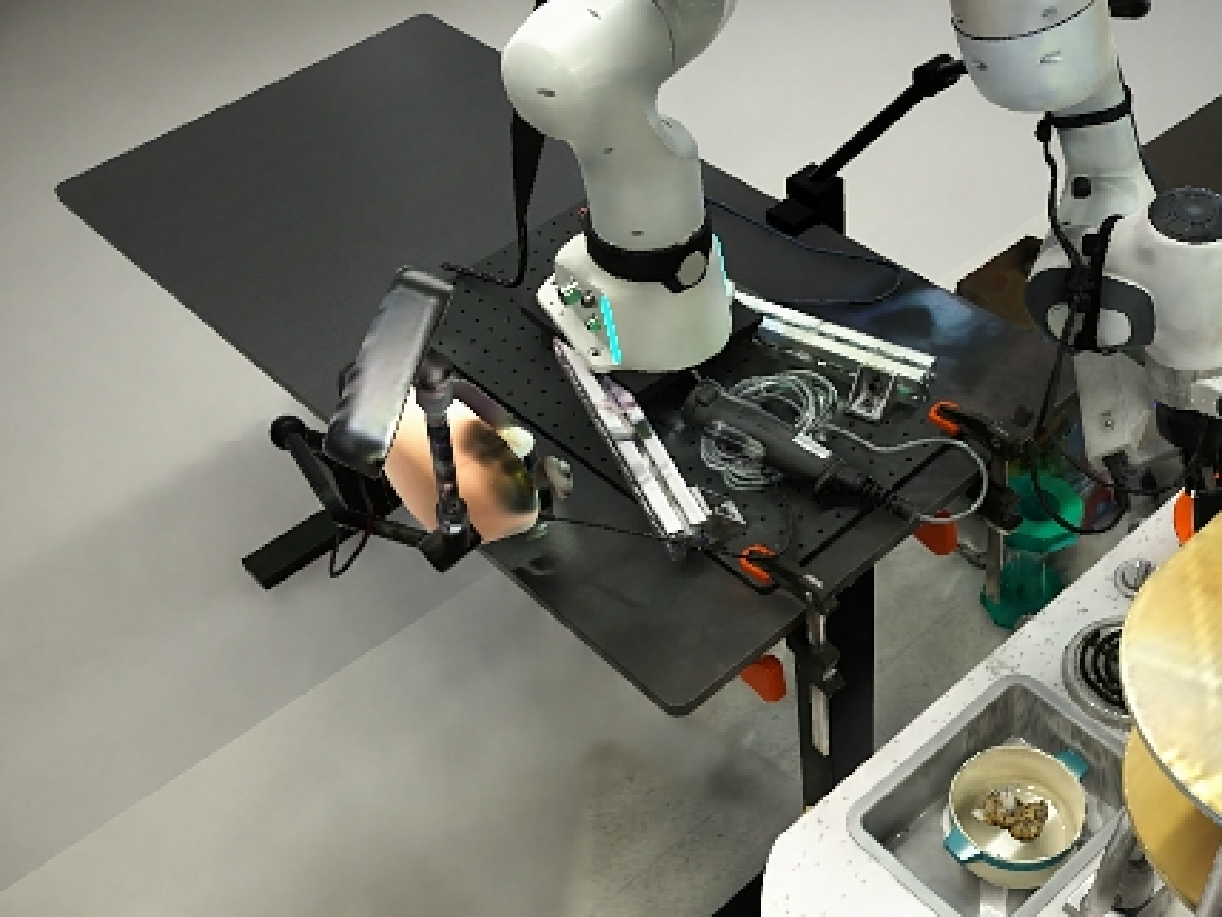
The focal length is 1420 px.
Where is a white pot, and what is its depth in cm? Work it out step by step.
Position in the image: (1001, 858)
Endpoints: (1011, 888), (1021, 746)
Size in pixels = sqrt((1021 - 1011)^2 + (888 - 746)^2) = 142 px
Actual size: about 13.4 cm
Depth = focal length * actual size / size in pixels = 1420 * 13.4 / 142 = 134.0 cm
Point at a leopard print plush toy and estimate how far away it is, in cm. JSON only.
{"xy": [992, 810], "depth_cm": 133.5}
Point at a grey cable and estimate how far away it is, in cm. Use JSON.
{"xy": [801, 391], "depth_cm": 143.8}
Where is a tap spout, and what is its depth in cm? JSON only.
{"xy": [1103, 895], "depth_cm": 107.2}
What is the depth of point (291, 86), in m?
2.001
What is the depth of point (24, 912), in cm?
192.3
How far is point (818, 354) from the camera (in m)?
1.471
